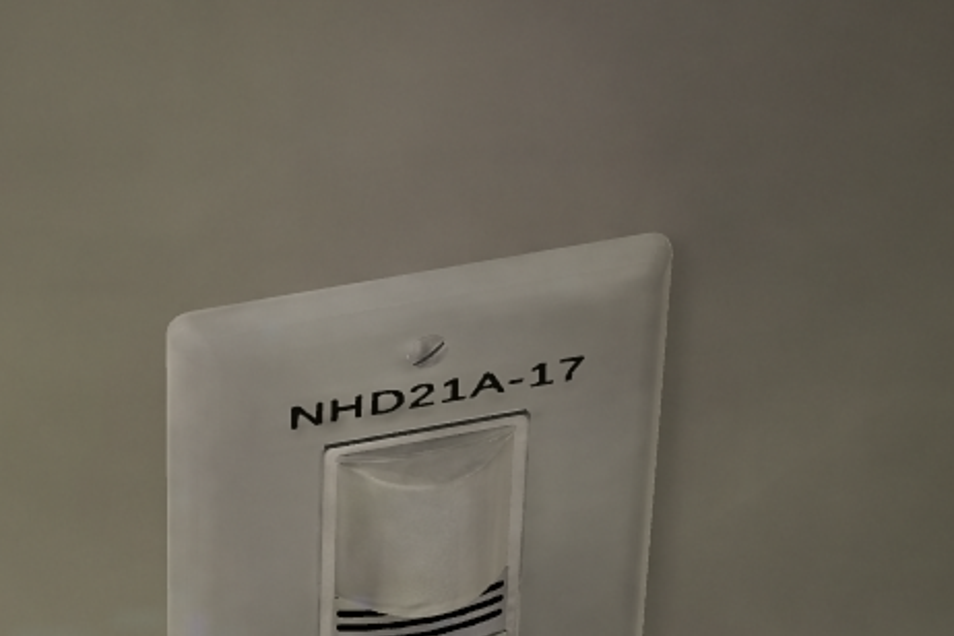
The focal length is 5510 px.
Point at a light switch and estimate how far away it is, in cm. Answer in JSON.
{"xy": [376, 529], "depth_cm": 84.0}
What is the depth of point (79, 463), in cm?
82.9
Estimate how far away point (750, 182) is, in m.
0.829
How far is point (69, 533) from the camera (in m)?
0.838
